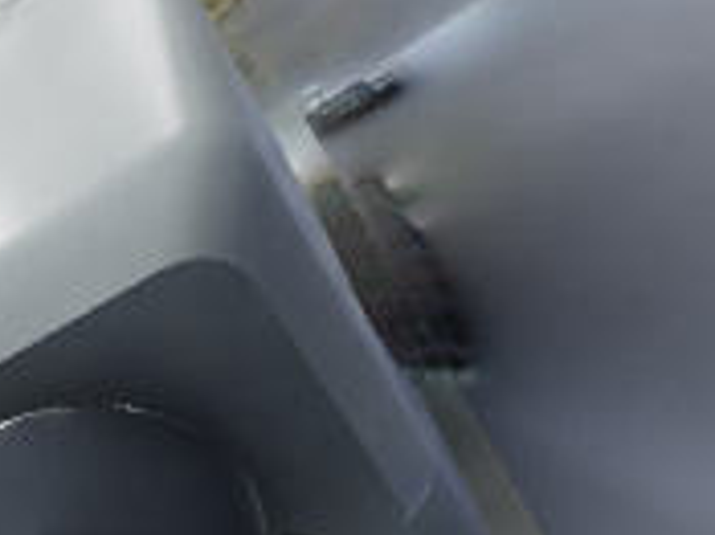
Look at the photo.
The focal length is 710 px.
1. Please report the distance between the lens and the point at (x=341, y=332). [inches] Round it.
I'd estimate 6 inches.
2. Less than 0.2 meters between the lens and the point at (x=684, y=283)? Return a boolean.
false
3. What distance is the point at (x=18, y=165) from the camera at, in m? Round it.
Depth: 0.16 meters.
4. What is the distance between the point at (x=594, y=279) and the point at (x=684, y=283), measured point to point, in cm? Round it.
It's about 3 centimeters.
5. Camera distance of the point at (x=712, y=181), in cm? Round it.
Depth: 43 centimeters.
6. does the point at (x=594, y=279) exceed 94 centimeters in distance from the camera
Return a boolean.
false
